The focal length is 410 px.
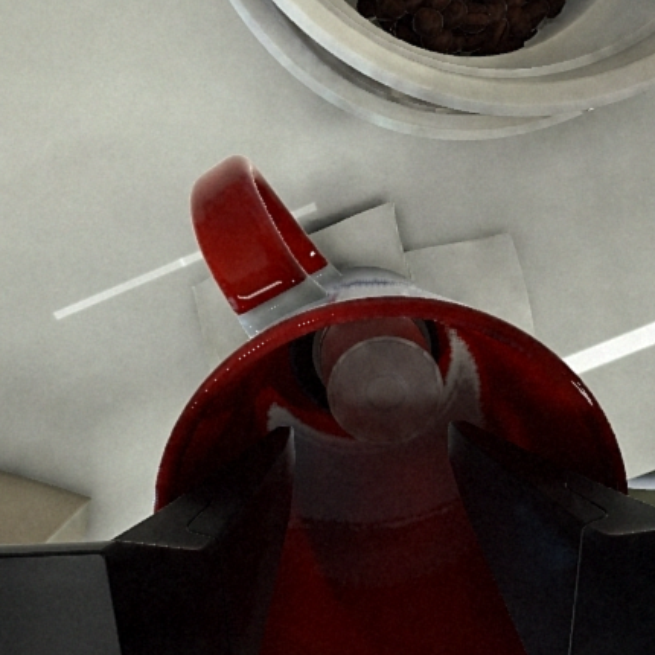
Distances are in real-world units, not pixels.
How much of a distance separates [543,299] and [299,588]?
14.7 centimetres

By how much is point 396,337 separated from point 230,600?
0.08 meters

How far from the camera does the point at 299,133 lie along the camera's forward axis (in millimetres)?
161

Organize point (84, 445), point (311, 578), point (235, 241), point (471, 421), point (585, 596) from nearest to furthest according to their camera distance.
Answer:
1. point (585, 596)
2. point (235, 241)
3. point (311, 578)
4. point (471, 421)
5. point (84, 445)

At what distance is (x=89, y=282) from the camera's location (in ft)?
0.59

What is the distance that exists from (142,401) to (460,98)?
17.6 centimetres

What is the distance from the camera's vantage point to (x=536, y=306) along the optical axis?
176mm

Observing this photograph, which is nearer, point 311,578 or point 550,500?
point 550,500

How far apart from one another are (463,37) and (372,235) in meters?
0.07

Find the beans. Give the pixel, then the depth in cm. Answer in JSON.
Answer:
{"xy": [451, 25], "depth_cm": 11.5}

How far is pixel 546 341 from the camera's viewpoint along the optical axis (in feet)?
0.59

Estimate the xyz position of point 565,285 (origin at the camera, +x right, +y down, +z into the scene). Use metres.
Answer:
(0.105, -0.019, 0.173)

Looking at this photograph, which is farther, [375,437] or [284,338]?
[375,437]

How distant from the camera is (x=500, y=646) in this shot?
0.09 metres

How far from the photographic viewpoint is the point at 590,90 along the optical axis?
8.7cm

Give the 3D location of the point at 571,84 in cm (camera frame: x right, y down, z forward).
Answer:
(5.5, -5.5, 8.7)

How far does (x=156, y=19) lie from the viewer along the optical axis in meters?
0.15

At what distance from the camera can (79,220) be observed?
0.17 m
